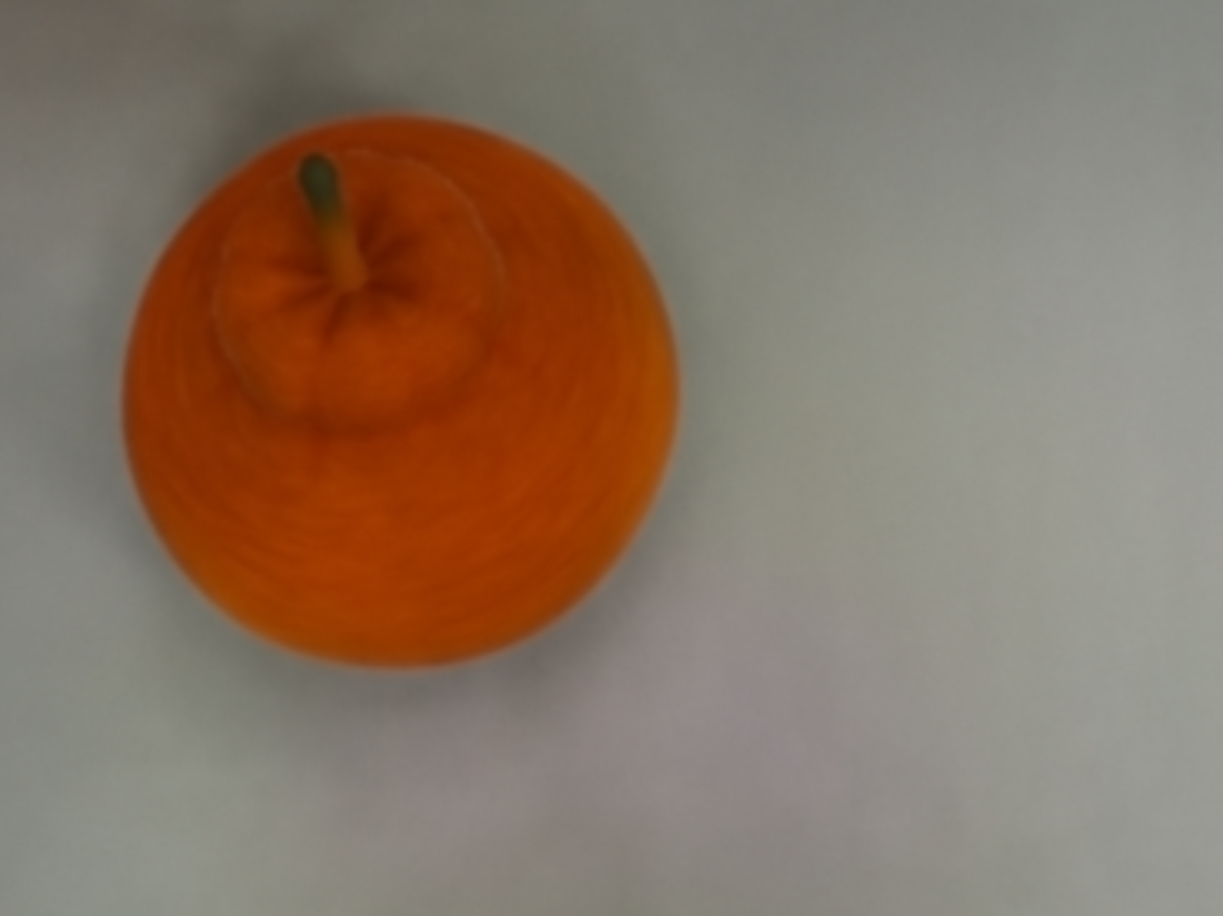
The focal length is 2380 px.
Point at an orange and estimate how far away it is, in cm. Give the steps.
Location: (491, 358)
Edges: (200, 592), (596, 196)
Span in the image = √((596 − 200)² + (592 − 196)²) = 560 px
True span ≈ 8.4 cm
Distance = focal length × true span / span in the image = 2380 × 8.4 / 560 = 35.7 cm
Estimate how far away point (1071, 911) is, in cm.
39.0
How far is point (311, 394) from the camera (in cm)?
32.3
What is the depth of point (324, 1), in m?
0.41
